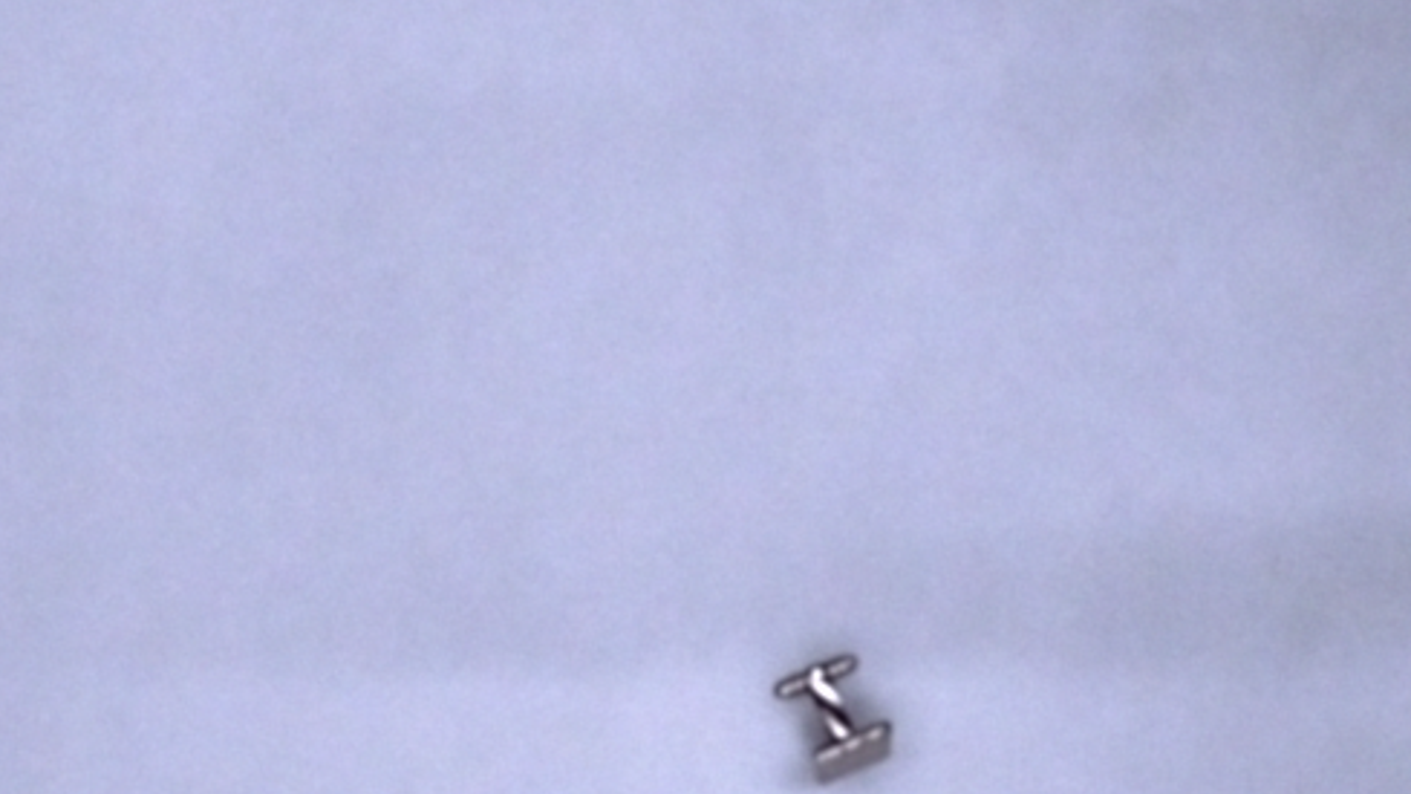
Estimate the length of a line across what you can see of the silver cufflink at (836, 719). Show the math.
True span ~ 2.2 cm
Edge pixels: (811, 666), (861, 770)
Apparent span = sqrt((861 - 811)**2 + (770 - 666)**2) = 115 px
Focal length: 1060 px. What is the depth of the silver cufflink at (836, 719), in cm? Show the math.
Depth = focal length * true span / apparent span = 1060 * 2.2 / 115 = 20.3 cm
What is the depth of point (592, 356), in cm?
21.5
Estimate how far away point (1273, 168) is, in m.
0.22
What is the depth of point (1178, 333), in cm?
21.4
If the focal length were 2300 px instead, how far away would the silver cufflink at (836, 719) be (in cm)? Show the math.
Depth = focal length * true span / apparent span = 2300 * 2.2 / 115 = 44.0 cm
